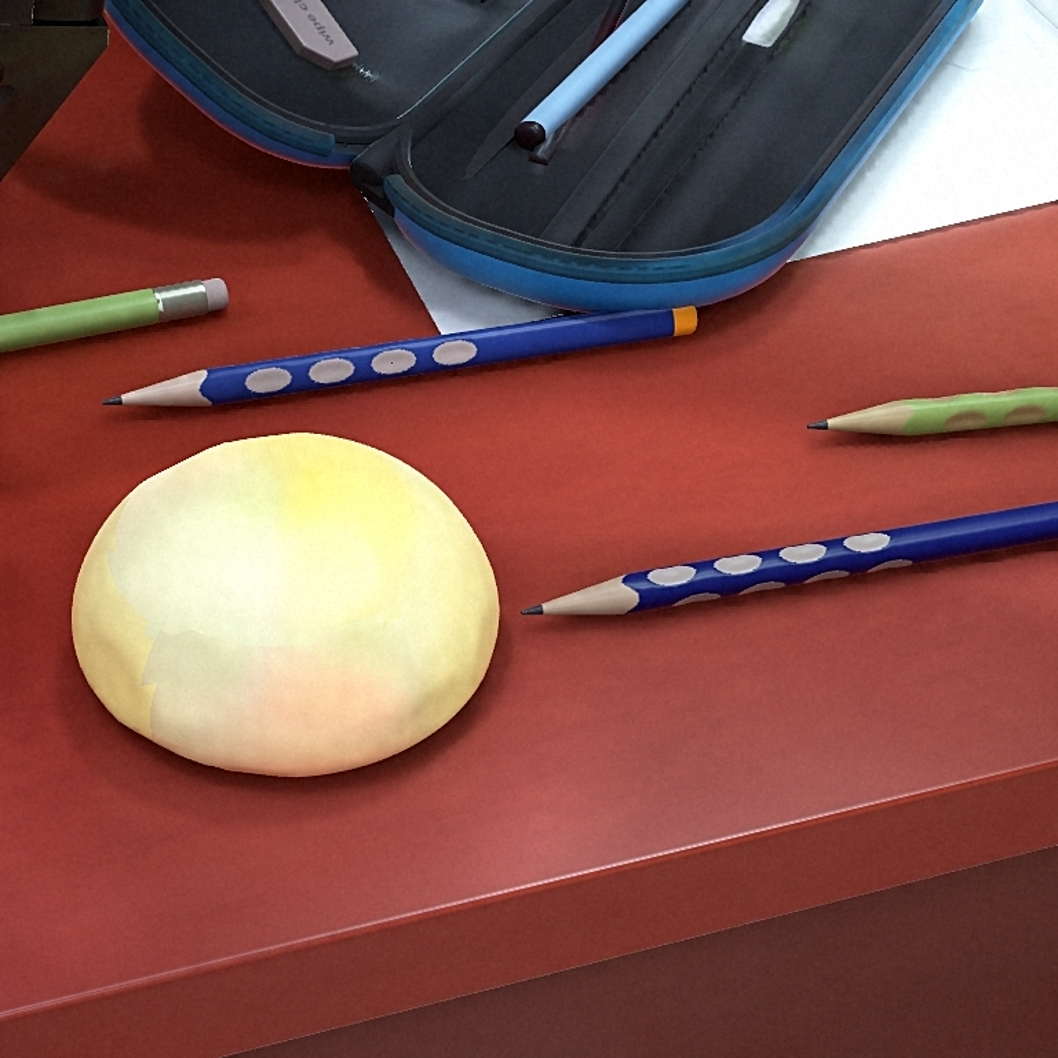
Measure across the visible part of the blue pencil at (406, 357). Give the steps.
True span ≈ 13.0 cm
Opposite edges: (102, 403), (696, 314)
Span in pixels = √((696 - 102)² + (403 - 314)²) = 601 px
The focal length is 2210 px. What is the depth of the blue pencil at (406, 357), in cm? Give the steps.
Depth = focal length · true span / span in pixels = 2210 · 13.0 / 601 = 47.8 cm
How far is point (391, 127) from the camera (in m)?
0.509
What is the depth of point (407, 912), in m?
0.361
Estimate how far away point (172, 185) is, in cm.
52.3
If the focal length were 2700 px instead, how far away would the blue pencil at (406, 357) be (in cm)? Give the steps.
Depth = focal length · true span / span in pixels = 2700 · 13.0 / 601 = 58.4 cm
